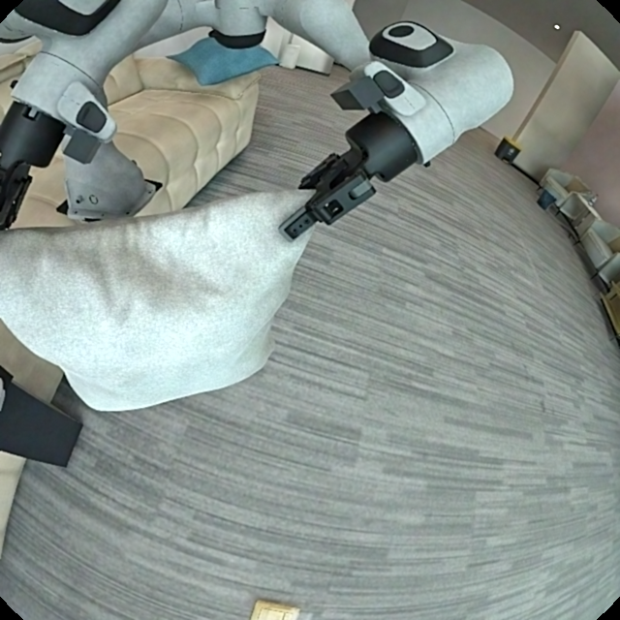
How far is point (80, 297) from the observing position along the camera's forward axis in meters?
0.225

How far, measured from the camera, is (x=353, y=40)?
0.335 m

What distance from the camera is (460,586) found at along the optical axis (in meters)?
0.547

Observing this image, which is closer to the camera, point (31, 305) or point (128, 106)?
point (31, 305)

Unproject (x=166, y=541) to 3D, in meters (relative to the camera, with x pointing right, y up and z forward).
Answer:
(-0.359, -0.577, 0.502)

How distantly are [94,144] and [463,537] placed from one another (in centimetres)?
122.9

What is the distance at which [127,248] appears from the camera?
261 millimetres

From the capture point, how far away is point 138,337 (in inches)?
10.18

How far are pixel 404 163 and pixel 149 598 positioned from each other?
40.03 inches

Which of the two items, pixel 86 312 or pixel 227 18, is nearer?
pixel 86 312

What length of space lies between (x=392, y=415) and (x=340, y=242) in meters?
0.757

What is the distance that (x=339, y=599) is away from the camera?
1.651 ft

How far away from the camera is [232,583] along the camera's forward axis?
0.480 metres

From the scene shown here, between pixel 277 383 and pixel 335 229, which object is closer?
pixel 277 383

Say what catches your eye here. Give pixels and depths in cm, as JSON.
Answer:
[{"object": "blue cushion", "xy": [207, 58], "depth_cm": 88.8}, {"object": "light grey cushion", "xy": [154, 344], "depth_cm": 27.6}]

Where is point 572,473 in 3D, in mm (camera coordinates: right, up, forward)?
(1313, -818, 866)

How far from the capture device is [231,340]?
0.334 meters

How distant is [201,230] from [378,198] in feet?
4.940
